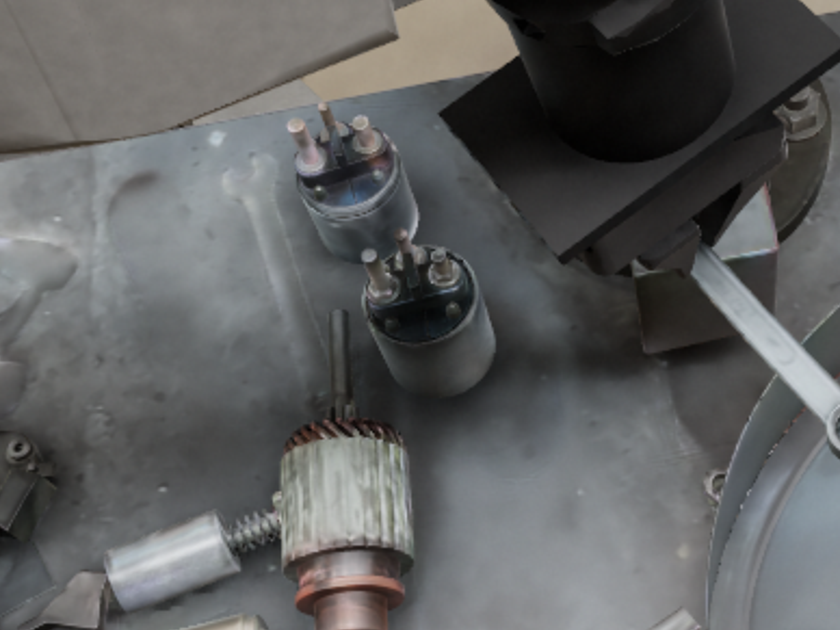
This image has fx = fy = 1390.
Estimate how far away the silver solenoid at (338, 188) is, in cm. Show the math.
Actual size ~ 4.7 cm
Edges: (305, 205), (399, 158)
Apparent size = sqrt((399 - 305)**2 + (205 - 158)**2) = 105 px
Depth = focal length * actual size / apparent size = 1390 * 4.7 / 105 = 62.2 cm
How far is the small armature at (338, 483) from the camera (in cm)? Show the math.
Actual size ~ 5.2 cm
Edges: (281, 483), (408, 483)
Apparent size = 408 - 281 = 127 px
Depth = focal length * actual size / apparent size = 1390 * 5.2 / 127 = 56.9 cm
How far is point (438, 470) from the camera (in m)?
0.616
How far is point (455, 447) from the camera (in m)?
0.620
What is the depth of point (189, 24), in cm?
27.9
